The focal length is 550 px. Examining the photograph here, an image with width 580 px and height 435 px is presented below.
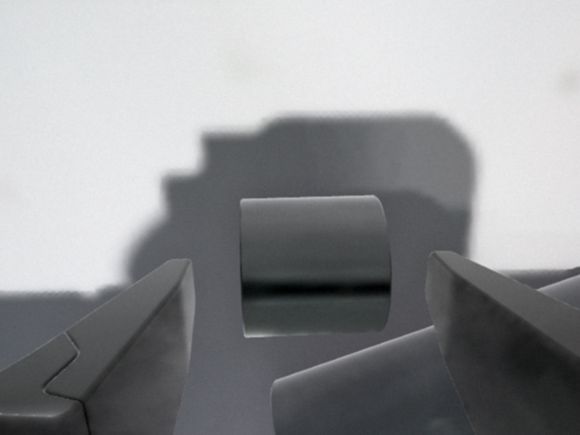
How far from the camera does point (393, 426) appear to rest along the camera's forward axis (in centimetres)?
11.6

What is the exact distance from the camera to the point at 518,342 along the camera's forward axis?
7.7cm

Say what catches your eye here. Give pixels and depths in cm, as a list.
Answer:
- small grey pipe ring (333, 253): 10.3 cm

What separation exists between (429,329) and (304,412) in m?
0.035

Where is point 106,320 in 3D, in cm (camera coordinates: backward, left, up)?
(-7.9, 2.6, -1.5)

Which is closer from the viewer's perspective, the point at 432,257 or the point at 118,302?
the point at 118,302

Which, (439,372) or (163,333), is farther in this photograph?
(439,372)

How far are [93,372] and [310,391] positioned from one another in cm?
7.0

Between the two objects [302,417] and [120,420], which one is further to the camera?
[302,417]

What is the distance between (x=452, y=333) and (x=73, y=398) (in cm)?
6.5

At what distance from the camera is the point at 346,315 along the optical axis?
0.106 m

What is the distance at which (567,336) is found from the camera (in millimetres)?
71

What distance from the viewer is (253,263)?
0.102m

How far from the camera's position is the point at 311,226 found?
105mm

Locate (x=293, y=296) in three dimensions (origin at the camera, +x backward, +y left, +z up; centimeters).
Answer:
(-10.3, -0.1, -1.5)

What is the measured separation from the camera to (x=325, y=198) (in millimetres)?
114

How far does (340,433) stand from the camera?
0.386 feet
